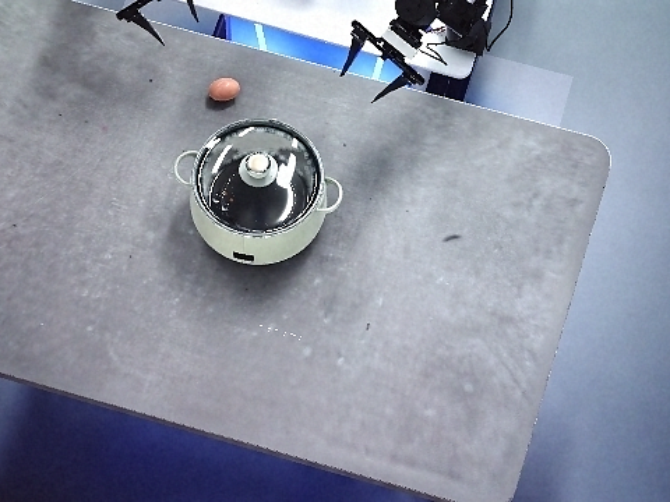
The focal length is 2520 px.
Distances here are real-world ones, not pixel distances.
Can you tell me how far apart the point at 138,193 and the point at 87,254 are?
155mm

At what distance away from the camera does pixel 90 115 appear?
472.6cm

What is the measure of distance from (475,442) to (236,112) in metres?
0.789

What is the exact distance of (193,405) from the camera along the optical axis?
448.4 cm

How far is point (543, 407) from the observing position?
17.391 feet

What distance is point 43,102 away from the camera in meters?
4.736

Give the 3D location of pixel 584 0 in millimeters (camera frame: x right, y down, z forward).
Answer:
(566, -569, 5721)

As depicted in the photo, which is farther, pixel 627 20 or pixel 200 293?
pixel 627 20

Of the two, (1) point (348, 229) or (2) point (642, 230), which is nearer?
(1) point (348, 229)

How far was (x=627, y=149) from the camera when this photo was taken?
5562mm

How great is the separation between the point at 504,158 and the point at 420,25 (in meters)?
0.360

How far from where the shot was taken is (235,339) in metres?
4.538

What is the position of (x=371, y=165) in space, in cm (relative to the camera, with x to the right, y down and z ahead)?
(6.9, -16.0, 469.1)

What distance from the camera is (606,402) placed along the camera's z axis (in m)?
5.308

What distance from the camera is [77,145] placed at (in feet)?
15.416

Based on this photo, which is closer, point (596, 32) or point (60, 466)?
point (60, 466)

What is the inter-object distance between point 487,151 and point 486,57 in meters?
0.980
